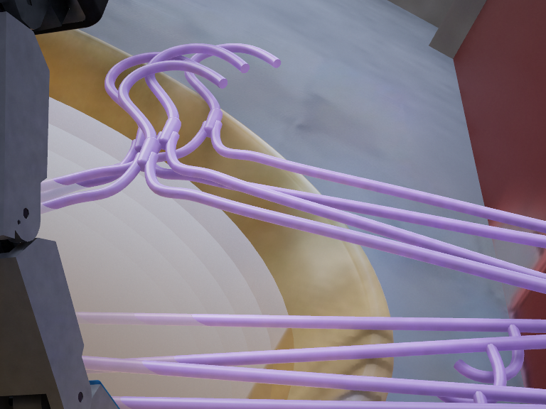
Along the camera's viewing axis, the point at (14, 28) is 0.233 metres out.
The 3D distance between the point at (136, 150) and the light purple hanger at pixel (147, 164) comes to 0.038 metres.
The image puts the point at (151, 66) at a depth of 0.485 metres.
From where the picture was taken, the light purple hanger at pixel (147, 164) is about 0.419 metres away.
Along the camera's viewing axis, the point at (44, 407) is 0.245 metres out.
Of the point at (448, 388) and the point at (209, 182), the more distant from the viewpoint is the point at (209, 182).
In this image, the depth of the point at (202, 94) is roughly 0.516 metres.
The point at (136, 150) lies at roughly 0.454 metres from the camera.
